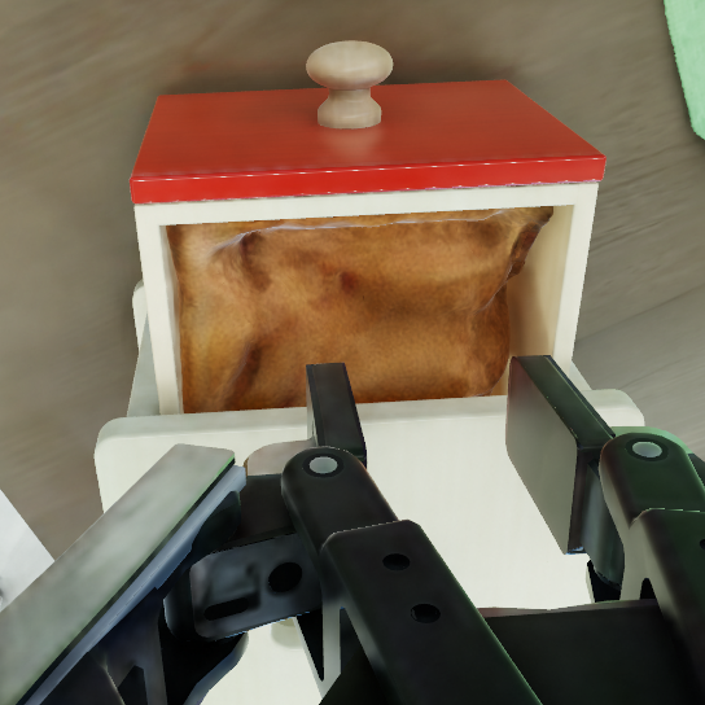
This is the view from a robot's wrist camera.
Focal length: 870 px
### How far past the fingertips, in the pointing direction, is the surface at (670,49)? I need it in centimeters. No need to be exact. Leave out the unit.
15

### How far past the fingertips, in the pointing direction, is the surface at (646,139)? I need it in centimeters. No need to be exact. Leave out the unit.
15

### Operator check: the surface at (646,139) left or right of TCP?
right

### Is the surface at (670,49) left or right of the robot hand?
right

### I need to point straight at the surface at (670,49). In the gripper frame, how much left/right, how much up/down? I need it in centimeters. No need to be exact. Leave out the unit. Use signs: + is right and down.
(11, -6)

